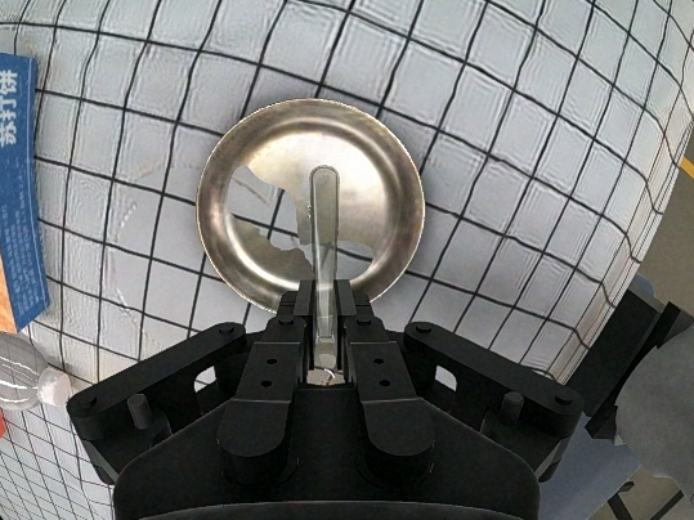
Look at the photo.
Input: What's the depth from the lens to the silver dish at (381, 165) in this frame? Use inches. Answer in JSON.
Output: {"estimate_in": 8.9}
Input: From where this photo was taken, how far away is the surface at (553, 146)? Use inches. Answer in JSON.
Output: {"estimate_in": 9.0}
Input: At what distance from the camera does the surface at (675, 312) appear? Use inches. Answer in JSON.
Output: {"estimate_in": 11.1}
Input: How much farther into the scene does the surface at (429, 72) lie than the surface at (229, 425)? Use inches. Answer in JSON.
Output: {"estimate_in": 5.8}
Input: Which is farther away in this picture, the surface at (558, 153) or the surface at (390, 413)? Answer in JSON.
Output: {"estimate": "surface at (558, 153)"}
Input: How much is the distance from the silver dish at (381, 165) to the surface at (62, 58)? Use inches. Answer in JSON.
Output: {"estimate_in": 8.9}
